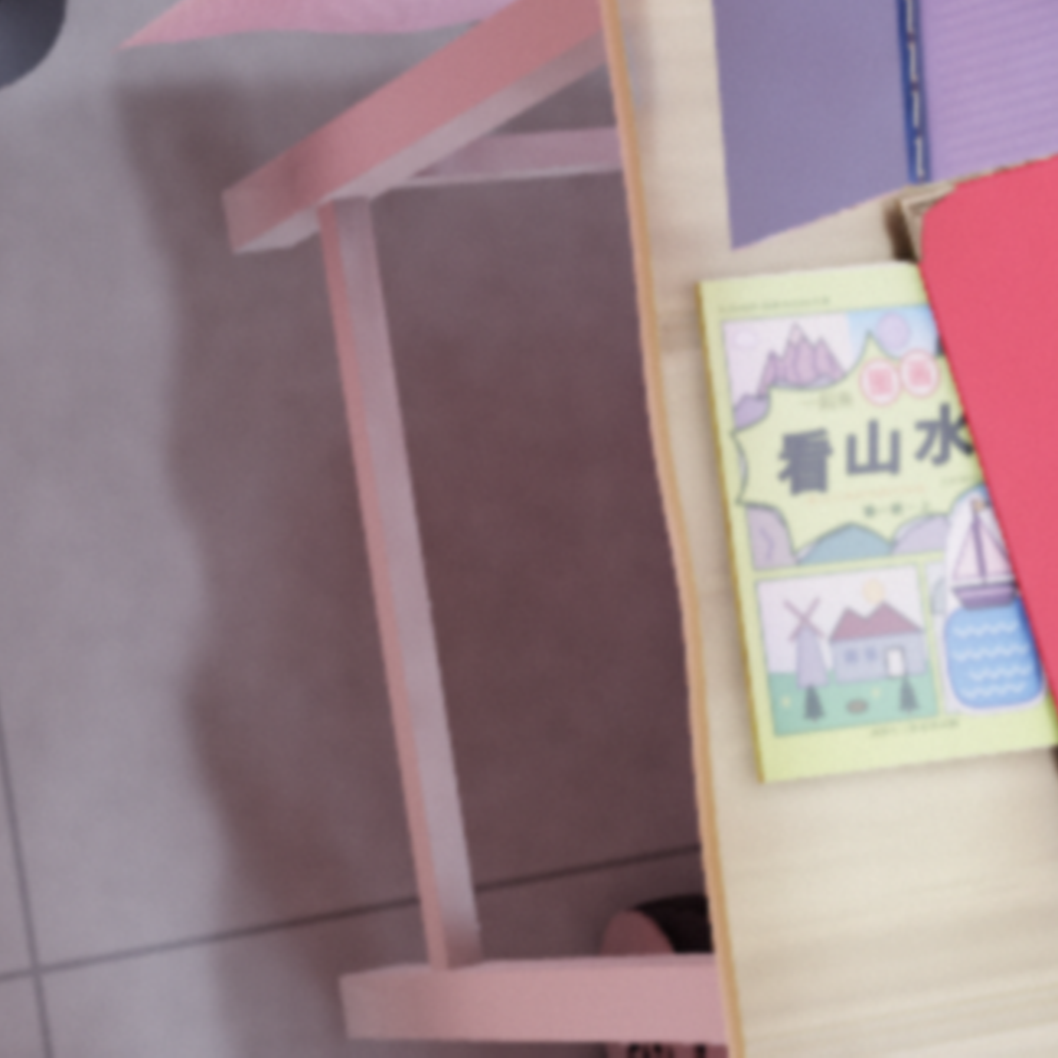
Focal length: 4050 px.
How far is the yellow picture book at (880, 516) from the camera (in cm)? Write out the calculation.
Physical span ≈ 21.0 cm
Edge pixels: (848, 268), (912, 763)
Span in pixels = √((912 − 848)² + (763 − 268)²) = 499 px
Depth = focal length × physical span ÷ span in pixels = 4050 × 21.0 ÷ 499 = 170.4 cm
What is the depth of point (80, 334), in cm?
232.8
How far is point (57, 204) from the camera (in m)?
2.332
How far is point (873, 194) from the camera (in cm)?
154.9
